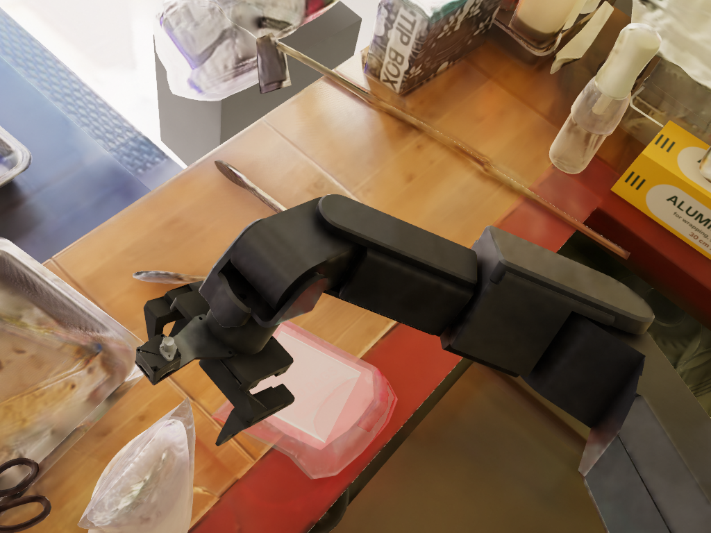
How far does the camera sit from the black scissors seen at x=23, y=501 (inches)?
About 30 inches from the camera.
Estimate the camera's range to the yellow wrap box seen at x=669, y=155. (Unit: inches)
The camera is 46 inches from the yellow wrap box seen at x=669, y=155.
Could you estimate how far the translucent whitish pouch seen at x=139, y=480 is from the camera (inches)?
Roughly 25 inches.
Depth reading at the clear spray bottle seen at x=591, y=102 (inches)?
44 inches from the camera.
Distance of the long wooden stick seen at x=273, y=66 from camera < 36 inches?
no
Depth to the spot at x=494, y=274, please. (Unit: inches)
Depth: 24 inches.
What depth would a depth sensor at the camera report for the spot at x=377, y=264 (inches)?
Roughly 24 inches from the viewpoint.
